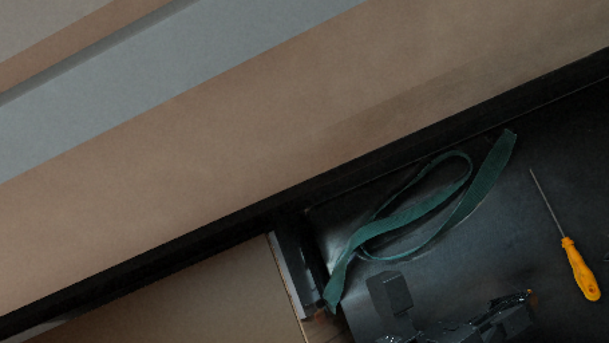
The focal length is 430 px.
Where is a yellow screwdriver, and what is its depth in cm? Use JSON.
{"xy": [593, 290], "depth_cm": 67.1}
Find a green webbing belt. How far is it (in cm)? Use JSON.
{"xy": [474, 193], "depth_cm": 72.3}
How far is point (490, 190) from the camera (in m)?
0.733
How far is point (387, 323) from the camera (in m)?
0.510
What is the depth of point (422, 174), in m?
0.750
